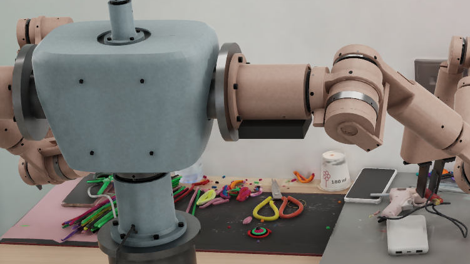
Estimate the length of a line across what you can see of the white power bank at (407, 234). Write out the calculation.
Real span: about 7.9 cm
Edges: (387, 236), (426, 233)
Span in the image = sqrt((426 - 387)^2 + (236 - 233)^2) = 39 px
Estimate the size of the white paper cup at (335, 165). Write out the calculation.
Real span: about 9.1 cm
Edges: (335, 150), (335, 191)
Span in the image = 191 - 150 = 41 px
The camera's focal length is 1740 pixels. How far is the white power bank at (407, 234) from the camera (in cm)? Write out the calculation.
Depth = focal length * real span / span in the image = 1740 * 7.9 / 39 = 352.5 cm
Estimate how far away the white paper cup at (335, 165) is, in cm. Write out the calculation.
Depth = focal length * real span / span in the image = 1740 * 9.1 / 41 = 386.2 cm
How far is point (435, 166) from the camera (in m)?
3.48
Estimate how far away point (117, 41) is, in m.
2.91
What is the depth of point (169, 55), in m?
2.85
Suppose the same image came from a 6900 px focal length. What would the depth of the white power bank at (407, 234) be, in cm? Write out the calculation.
Depth = focal length * real span / span in the image = 6900 * 7.9 / 39 = 1397.7 cm
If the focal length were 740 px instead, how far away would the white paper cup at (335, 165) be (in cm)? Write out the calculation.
Depth = focal length * real span / span in the image = 740 * 9.1 / 41 = 164.2 cm
